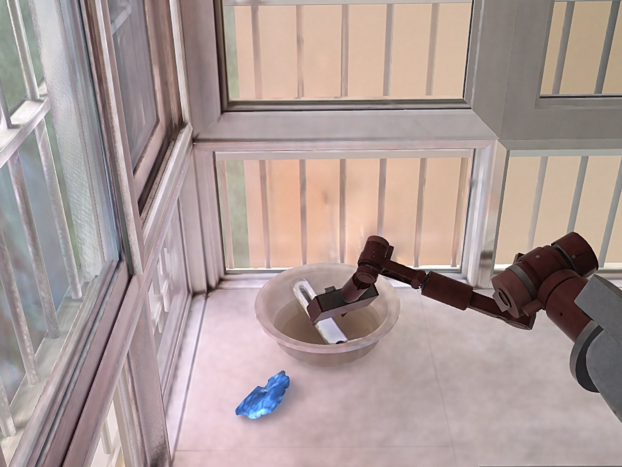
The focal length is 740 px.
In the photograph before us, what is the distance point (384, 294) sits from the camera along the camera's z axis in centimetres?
199.5

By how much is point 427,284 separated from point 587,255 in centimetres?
44.1

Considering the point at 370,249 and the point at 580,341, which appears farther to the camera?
the point at 370,249

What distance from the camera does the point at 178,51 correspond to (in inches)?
69.35

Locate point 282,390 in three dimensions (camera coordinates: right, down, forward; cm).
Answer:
(-7.0, 38.2, 180.4)

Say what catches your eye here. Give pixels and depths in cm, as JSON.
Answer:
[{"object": "blue cloth", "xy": [263, 400], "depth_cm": 178.0}]

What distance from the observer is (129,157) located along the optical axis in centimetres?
125.6

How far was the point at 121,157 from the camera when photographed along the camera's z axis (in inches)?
47.99

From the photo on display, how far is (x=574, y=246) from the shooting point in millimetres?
1298

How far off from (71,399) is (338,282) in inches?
45.60

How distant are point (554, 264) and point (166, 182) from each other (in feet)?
2.619

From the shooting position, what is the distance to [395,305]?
1930 millimetres

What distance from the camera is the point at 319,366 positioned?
1.892 metres

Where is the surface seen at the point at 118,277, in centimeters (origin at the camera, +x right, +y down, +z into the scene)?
(-33.0, 7.5, 126.5)

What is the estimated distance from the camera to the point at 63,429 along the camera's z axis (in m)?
0.985

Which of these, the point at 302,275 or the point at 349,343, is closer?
the point at 349,343

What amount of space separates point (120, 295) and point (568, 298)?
756 mm

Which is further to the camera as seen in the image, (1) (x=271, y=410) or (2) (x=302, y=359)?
(2) (x=302, y=359)
